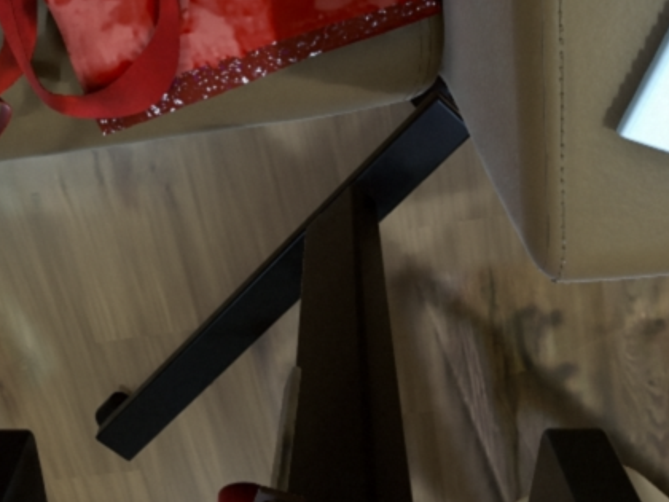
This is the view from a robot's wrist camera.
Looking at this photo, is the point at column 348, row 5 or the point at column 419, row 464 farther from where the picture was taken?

the point at column 419, row 464

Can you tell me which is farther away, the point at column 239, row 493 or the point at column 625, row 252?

the point at column 239, row 493

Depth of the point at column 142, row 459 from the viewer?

119.4 centimetres

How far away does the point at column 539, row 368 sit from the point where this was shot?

111.6 centimetres

